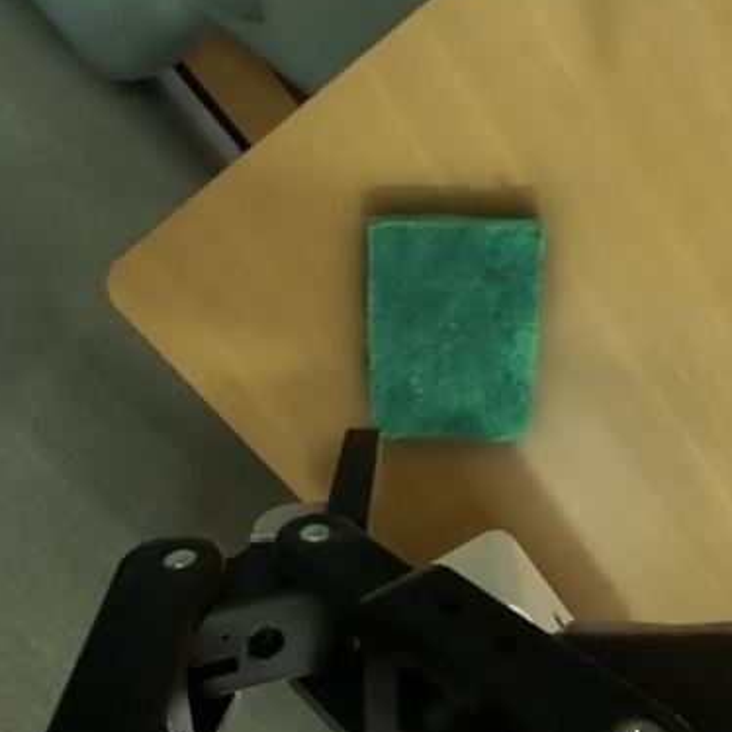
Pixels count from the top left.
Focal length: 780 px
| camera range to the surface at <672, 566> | 32.3 centimeters |
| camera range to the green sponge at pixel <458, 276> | 26.9 centimeters |
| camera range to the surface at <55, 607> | 31.6 centimeters |
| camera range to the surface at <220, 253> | 29.0 centimeters |
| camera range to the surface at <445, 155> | 27.1 centimeters |
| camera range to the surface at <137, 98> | 68.1 centimeters |
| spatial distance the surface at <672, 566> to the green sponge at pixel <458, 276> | 16.4 centimeters |
